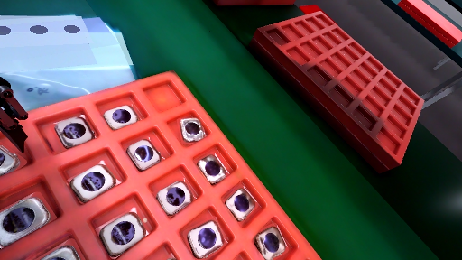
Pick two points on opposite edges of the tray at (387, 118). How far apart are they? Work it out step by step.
True span ≈ 46.3 cm
Edges: (287, 19), (410, 138)
Span in pixels = √((410 - 287)² + (138 - 19)²) = 171 px
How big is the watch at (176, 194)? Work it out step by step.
True span ≈ 4.6 cm
Edges: (160, 205), (189, 186)
Span in pixels = √((189 - 160)² + (205 - 186)²) = 35 px
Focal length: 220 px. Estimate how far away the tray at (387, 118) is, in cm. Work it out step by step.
Distance = focal length × true span / span in pixels = 220 × 46.3 / 171 = 59.6 cm
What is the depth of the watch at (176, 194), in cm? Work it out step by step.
Distance = focal length × true span / span in pixels = 220 × 4.6 / 35 = 28.9 cm
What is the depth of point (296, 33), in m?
0.67
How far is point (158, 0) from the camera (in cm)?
57.8
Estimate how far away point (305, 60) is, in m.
0.60
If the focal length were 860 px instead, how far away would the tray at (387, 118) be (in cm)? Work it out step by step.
Distance = focal length × true span / span in pixels = 860 × 46.3 / 171 = 232.9 cm
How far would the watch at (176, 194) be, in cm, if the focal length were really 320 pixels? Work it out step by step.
Distance = focal length × true span / span in pixels = 320 × 4.6 / 35 = 42.1 cm
